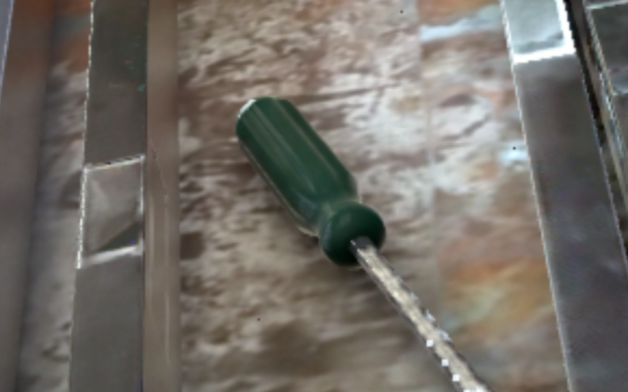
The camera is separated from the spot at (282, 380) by 52.1cm.
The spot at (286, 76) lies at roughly 65.5cm from the camera.
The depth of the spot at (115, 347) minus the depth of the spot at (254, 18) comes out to -21.6cm.
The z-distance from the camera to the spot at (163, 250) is 54.7cm.
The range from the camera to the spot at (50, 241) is 60.1cm.
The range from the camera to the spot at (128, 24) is 61.9cm.
